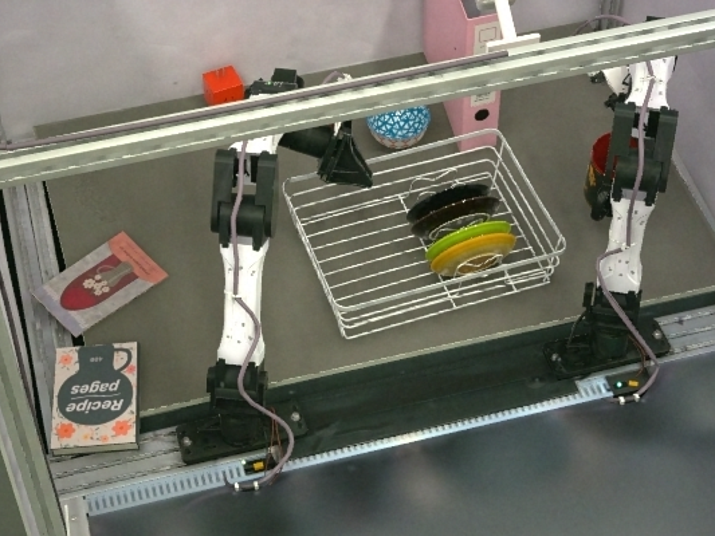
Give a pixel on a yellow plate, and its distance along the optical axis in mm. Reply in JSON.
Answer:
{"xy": [448, 265], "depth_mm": 2558}

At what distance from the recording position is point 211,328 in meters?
2.577

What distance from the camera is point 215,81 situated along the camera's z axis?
9.466 feet

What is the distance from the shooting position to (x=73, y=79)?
2.847 metres

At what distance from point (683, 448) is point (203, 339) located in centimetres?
79.1

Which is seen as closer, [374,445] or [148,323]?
[374,445]

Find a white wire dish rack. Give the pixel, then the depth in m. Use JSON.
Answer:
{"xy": [411, 292], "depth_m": 2.480}

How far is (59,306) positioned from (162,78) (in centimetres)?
53.3

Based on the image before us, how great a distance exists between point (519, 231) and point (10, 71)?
958mm

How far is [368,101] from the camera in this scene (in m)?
1.583

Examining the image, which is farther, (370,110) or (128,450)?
(128,450)

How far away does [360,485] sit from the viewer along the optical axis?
7.808ft

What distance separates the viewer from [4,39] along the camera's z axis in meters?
2.739

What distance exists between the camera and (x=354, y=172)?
253.0cm

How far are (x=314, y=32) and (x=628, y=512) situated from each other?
1109 mm

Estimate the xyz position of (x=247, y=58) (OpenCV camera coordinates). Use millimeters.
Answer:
(-207, -395, 2924)

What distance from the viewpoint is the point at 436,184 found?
9.167 feet

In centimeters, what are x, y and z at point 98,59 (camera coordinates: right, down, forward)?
(-47.2, -38.0, 282.9)

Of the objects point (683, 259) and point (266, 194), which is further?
point (683, 259)
